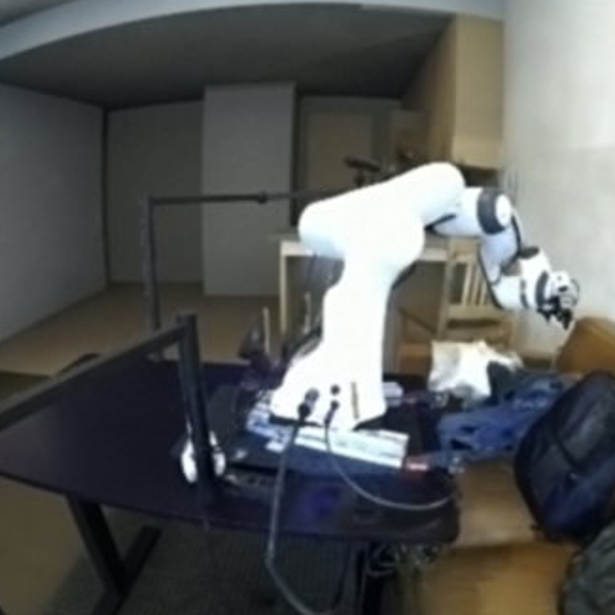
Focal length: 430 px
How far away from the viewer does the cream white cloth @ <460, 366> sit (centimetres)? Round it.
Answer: 131 cm.
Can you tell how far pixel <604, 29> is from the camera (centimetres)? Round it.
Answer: 111 cm.
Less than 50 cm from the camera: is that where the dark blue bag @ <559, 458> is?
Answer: Nope.
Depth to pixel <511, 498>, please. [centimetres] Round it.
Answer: 97 cm.
